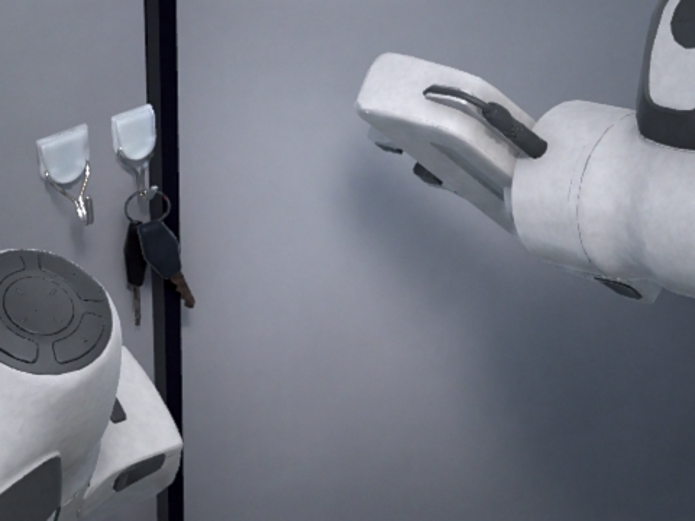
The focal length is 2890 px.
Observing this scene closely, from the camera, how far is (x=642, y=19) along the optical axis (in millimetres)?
1744

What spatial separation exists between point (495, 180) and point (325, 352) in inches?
11.37

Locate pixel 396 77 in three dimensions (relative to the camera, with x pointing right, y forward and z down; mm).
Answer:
(25, 1494, -95)

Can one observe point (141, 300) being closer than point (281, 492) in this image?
Yes

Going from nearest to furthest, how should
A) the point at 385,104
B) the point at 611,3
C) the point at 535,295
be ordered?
the point at 385,104 → the point at 611,3 → the point at 535,295

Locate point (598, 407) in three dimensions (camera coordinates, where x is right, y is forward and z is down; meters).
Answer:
(0.171, 1.960, 0.100)

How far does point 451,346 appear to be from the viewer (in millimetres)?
1833

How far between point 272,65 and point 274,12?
0.04 m

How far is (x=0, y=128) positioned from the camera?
151.8 centimetres

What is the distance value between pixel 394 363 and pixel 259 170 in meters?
0.22

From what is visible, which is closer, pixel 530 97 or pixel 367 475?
pixel 530 97

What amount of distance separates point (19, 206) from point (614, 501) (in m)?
0.64

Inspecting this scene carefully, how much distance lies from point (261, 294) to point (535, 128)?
10.58 inches

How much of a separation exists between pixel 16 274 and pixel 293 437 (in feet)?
1.80

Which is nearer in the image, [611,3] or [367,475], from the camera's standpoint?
[611,3]

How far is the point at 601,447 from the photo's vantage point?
6.530 feet

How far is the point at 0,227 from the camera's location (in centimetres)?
156.1

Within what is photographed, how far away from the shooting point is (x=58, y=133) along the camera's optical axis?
1541 millimetres

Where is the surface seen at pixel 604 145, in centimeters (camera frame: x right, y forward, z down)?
(13.1, 146.8, -5.9)

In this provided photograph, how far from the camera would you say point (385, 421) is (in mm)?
1843

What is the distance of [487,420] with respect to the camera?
6.235ft

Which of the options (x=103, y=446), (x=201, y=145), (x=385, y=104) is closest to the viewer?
(x=103, y=446)

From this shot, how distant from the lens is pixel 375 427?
1841 mm
